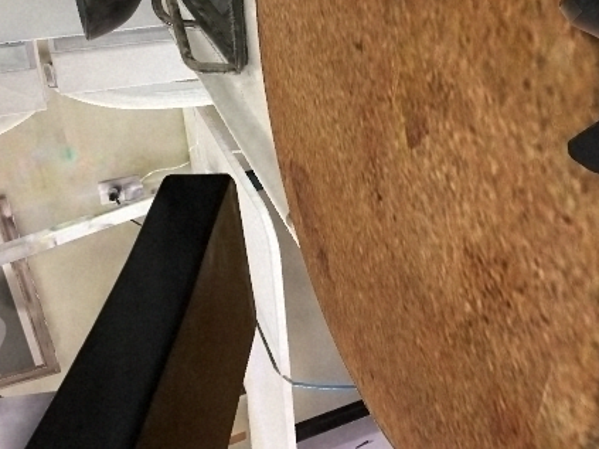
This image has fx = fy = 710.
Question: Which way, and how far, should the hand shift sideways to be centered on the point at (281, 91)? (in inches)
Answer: 1.8 in to the left

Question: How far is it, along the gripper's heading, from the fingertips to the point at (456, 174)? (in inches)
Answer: about 1.9 in

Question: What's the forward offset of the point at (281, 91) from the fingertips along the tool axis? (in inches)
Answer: about 5.9 in

